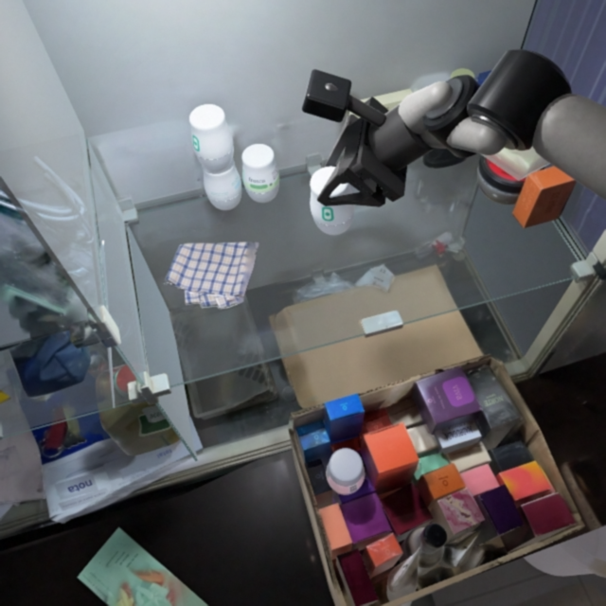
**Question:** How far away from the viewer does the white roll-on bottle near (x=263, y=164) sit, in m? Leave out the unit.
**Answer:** 0.814

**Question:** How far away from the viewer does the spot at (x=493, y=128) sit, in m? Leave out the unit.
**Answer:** 0.468

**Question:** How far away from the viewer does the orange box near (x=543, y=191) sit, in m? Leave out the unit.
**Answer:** 0.770

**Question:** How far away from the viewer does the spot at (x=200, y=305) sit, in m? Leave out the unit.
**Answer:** 0.792

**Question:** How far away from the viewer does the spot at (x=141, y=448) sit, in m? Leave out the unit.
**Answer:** 0.953

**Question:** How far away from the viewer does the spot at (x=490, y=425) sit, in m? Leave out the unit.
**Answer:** 0.834

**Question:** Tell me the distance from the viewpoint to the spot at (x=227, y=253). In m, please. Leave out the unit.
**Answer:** 0.828

